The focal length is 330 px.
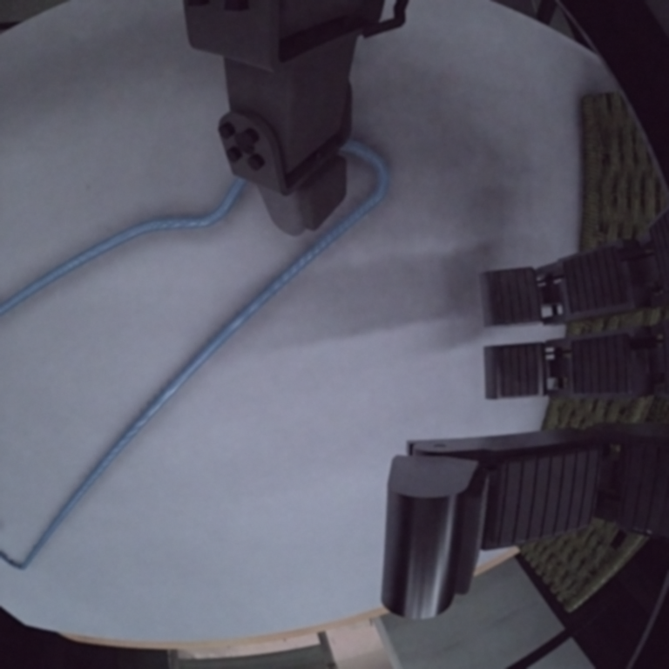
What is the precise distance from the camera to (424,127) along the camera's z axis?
120 millimetres

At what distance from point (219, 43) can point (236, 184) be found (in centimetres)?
6.9

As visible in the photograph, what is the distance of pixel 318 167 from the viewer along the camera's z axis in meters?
0.082

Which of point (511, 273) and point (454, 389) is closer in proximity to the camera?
point (511, 273)

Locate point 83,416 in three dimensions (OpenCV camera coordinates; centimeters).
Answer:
(-11.9, 3.9, 12.4)

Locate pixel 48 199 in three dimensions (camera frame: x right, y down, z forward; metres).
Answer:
(-0.112, -0.053, 0.090)

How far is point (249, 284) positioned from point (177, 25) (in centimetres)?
11.3

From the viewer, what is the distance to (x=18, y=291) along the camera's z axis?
0.317 ft

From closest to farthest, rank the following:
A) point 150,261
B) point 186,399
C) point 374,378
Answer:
1. point 150,261
2. point 186,399
3. point 374,378

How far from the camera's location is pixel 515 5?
0.273 m

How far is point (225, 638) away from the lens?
23.7 centimetres

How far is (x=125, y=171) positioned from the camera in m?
0.097

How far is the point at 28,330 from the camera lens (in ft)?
0.339

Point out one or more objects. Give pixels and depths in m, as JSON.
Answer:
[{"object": "blue hanger", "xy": [280, 282], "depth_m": 0.124}]

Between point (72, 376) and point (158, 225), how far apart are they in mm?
80

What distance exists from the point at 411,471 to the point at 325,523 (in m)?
0.168

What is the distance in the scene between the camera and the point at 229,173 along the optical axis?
0.109 m

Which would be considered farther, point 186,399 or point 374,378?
point 374,378
